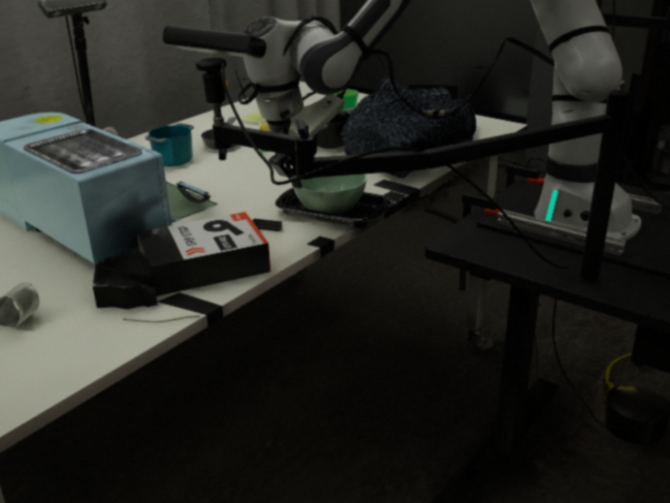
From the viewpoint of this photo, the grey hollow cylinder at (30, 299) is 1.3 meters away.
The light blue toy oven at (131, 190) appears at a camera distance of 1.4 meters.
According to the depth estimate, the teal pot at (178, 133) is 2.0 meters from the camera.
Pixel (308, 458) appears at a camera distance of 2.1 meters.
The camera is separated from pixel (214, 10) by 2.8 meters.
